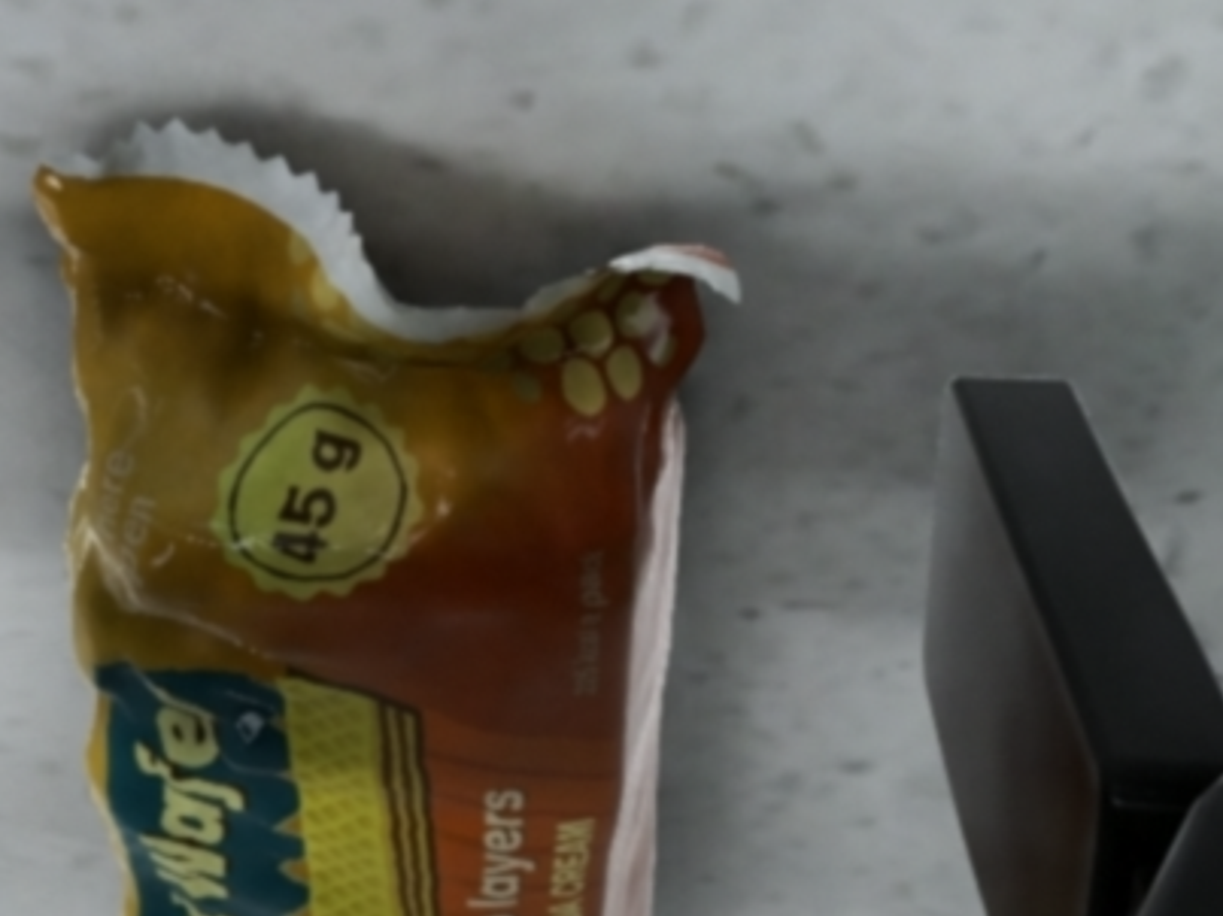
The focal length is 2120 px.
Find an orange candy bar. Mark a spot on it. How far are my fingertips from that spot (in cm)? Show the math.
Where the fingertips would meet: at (354, 452), depth: about 13.3 cm
Orange candy bar: at (292, 750), depth: about 14.6 cm
Forward = object depth - fingertip depth = 14.6 - 13.3 = 1.3 cm
Right of the fingertips: about -0.5 cm
Down from the fingertips: about 2.2 cm
Total distance = sqrt(forward^2 + right^2 + down^2) = sqrt(1.3^2 + (-0.5)^2 + 2.2^2) = 2.6 cm
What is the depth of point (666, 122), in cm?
14.4
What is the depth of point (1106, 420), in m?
0.162
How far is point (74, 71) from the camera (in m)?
0.142
